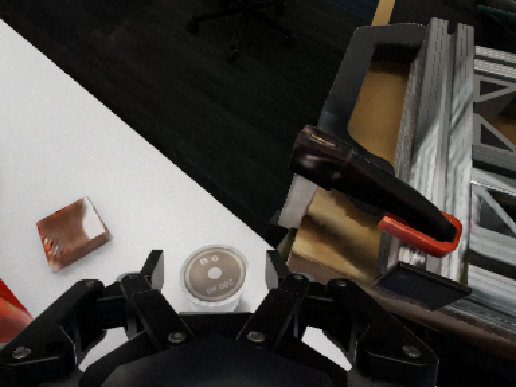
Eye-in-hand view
<question>You're trying to reach the point at (x=20, y=225). Move left or right?</question>
<answer>To grasp the point at (x=20, y=225), the jaws have to slide left.</answer>
<question>What horizontal-and-vertical displacement aligns the gripper with the point at (x=46, y=278)? A rough figure will do.</question>
<answer>Relative to where the gripper currently aims, the point at (x=46, y=278) lies 13 cm to the left and 3 cm down.</answer>
<question>The point at (x=46, y=278): still ahead of the fingertips after they advance 3 cm in the direction they face? True or false?</question>
<answer>true</answer>
<question>pointing line of jaws within 3 cm of the point at (x=237, y=265)
True or false?</question>
<answer>true</answer>
